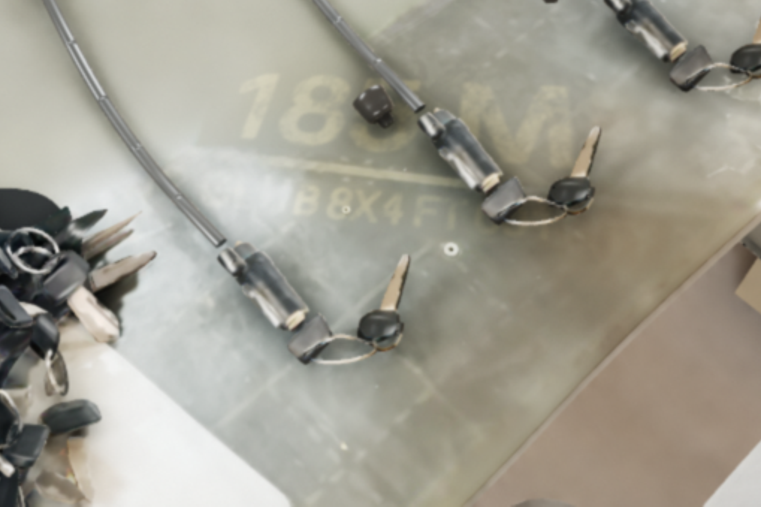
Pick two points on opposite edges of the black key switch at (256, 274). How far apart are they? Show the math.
True size ~ 5.1 cm
Opposite edges: (233, 248), (299, 325)
Apparent size = sqrt((299 - 233)**2 + (325 - 248)**2) = 101 px
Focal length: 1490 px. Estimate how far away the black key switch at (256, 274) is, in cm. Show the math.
Distance from the camera = focal length * true size / apparent size = 1490 * 5.1 / 101 = 75.2 cm
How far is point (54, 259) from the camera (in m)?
0.72
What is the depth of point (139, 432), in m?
0.71
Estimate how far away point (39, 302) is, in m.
0.74
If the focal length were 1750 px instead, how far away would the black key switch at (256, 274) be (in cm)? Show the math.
Distance from the camera = focal length * true size / apparent size = 1750 * 5.1 / 101 = 88.4 cm
